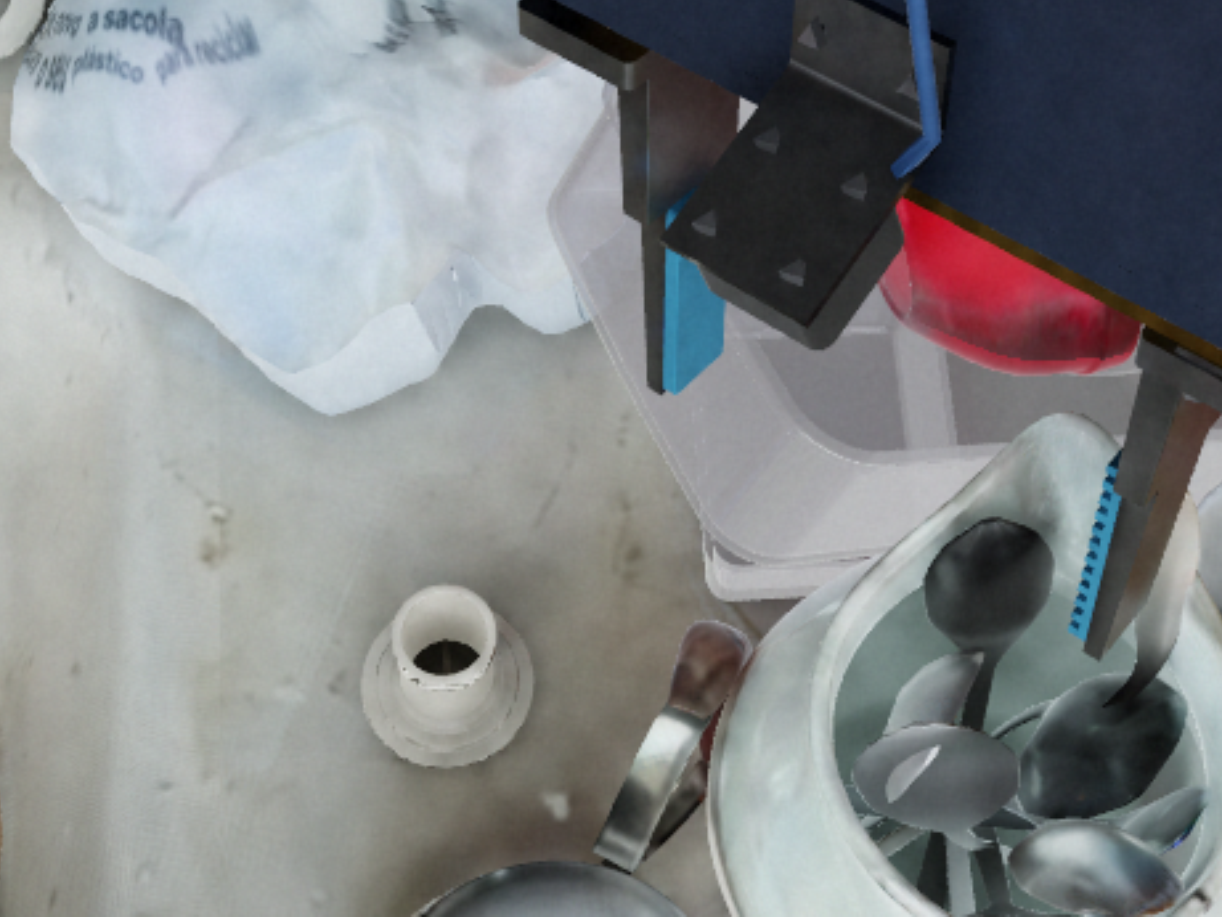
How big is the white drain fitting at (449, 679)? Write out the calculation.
Physical size ≈ 5.0 cm
Edge pixels: (390, 749), (502, 617)
Size in the image = √((502 - 390)² + (749 - 617)²) = 173 px
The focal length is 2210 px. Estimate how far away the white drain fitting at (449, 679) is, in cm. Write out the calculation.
Depth = focal length · physical size / size in the image = 2210 · 5.0 / 173 = 63.9 cm
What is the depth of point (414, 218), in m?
0.64
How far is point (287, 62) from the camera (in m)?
0.65
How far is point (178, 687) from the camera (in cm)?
64.7
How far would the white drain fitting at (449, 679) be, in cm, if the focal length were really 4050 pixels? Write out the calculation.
Depth = focal length · physical size / size in the image = 4050 · 5.0 / 173 = 117.1 cm
